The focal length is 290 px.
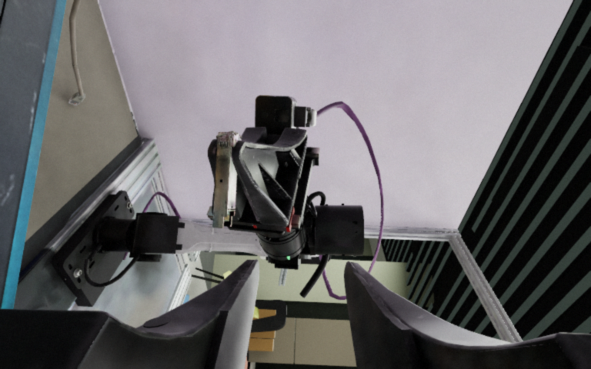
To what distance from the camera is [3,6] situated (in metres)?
0.079

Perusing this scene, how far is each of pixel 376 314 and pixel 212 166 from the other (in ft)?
0.422

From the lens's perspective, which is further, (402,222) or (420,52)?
(402,222)

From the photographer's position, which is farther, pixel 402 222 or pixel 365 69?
pixel 402 222

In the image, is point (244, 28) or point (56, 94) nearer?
point (56, 94)

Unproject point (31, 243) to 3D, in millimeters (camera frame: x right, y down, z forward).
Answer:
(-405, 90, 449)

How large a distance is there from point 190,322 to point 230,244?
0.519 metres

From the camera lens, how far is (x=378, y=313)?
0.090 meters

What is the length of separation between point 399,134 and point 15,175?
0.790m

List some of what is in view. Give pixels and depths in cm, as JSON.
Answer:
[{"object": "grey cables", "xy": [74, 64], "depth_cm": 40.0}]

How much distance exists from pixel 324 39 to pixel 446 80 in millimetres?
306

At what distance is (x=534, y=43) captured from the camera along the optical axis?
2.100 feet

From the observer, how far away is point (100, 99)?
0.571 meters

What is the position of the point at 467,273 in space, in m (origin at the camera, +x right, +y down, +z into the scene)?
(0.502, 0.260, 0.853)

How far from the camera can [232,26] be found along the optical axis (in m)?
0.634

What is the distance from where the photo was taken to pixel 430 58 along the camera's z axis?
2.172 feet

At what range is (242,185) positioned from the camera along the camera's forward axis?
19.0 cm

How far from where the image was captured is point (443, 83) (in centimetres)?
69.5
